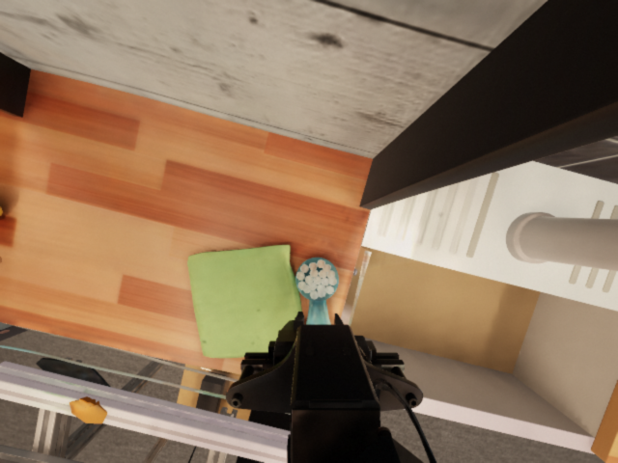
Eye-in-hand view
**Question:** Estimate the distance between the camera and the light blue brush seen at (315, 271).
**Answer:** roughly 0.17 metres

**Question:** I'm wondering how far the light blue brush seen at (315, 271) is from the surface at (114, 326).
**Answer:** roughly 0.21 metres

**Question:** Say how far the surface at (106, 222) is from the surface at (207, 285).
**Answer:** roughly 0.11 metres

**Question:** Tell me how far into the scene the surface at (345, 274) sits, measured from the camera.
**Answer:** roughly 0.19 metres

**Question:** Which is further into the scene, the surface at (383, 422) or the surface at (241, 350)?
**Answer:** the surface at (383, 422)

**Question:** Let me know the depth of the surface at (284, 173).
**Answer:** roughly 0.18 metres

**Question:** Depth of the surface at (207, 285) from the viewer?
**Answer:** roughly 0.18 metres

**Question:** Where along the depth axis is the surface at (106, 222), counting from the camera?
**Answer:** roughly 0.18 metres

